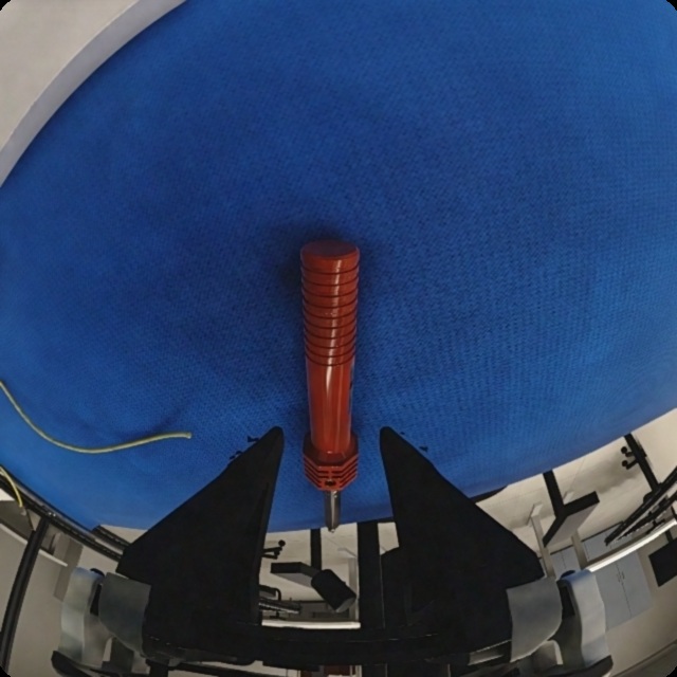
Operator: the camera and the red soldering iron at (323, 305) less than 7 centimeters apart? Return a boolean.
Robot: False
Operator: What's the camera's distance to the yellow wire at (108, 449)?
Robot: About 16 centimeters.
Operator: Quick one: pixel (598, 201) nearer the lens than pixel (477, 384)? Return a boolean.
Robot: True
